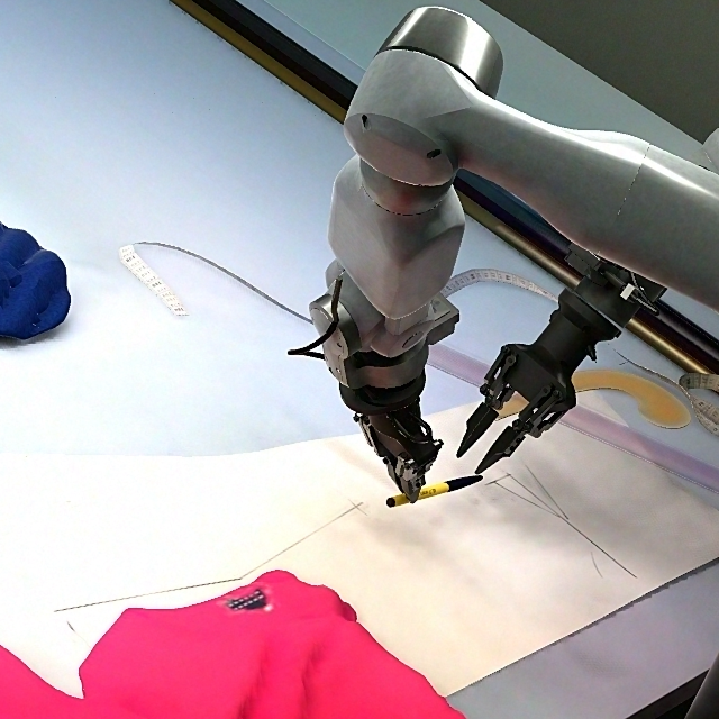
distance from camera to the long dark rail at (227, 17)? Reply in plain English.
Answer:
Around 9.7 ft.
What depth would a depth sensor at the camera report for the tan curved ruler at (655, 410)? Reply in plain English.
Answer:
Roughly 7.9 ft from the viewpoint.
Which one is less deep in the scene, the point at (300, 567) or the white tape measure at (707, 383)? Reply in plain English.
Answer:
The point at (300, 567), I think.
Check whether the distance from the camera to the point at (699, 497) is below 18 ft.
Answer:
Yes
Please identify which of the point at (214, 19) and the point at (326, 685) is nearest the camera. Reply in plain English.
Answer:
Looks like the point at (326, 685).
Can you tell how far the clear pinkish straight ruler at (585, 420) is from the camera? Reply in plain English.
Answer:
It's 7.7 ft away.
